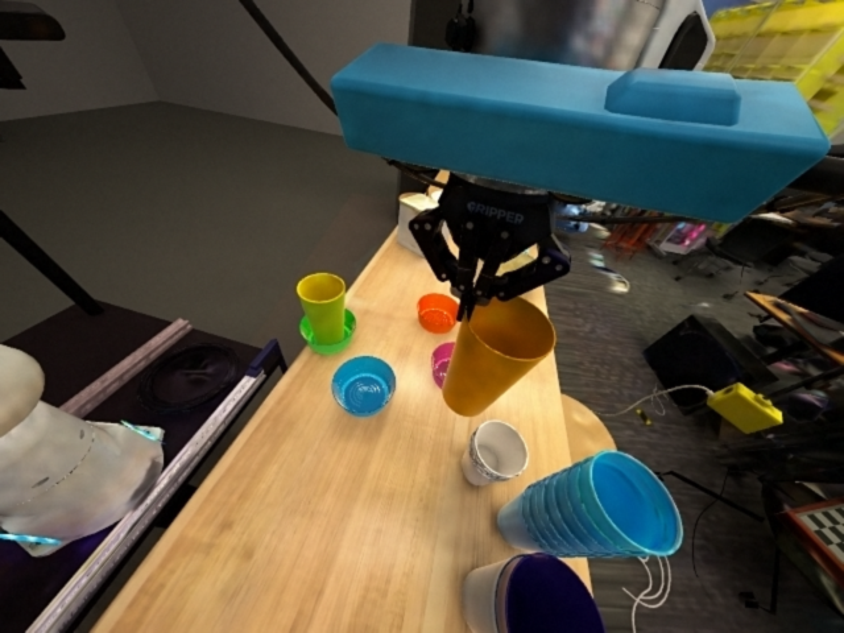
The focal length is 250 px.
### I'm curious how wide the blue bowl at (368, 377) is. Give it in centimetres. Reply in plain English.
I'd say 12 centimeters.

### Estimate the distance that separates the blue bowl at (368, 377) and the orange tumbler at (489, 368). Give it in centimetres. Reply in plain English.
That's roughly 36 centimeters.

### Which sits in front relative to the camera, the light blue cup at (617, 501) or the yellow tumbler at (311, 285)? Reply in plain English.
That's the light blue cup.

### At what distance from the camera does the yellow-green tumbler at (327, 314) appear in centimetres? Reply in plain English.
49 centimeters or so.

